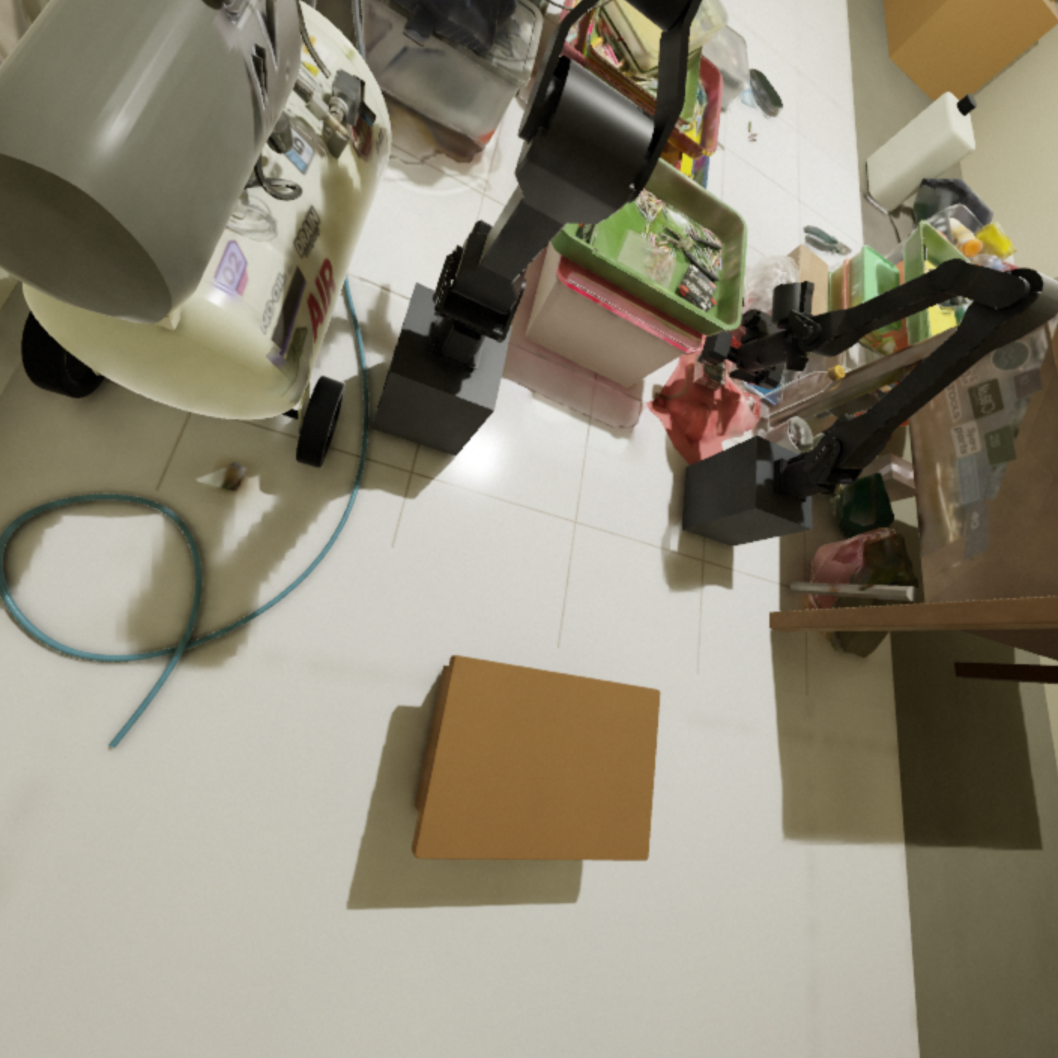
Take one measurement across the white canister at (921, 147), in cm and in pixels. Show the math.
Actual size ≈ 20.6 cm
Edge pixels: (904, 127), (943, 173)
Apparent size = √((943 − 904)² + (173 − 127)²) = 60 px
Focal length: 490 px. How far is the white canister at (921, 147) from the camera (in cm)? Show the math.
Distance = focal length × actual size ÷ apparent size = 490 × 20.6 ÷ 60 = 168.2 cm
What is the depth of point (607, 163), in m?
0.294
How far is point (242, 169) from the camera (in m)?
0.364
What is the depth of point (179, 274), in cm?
32.6
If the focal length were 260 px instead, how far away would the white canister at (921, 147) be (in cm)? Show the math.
Distance = focal length × actual size ÷ apparent size = 260 × 20.6 ÷ 60 = 89.3 cm
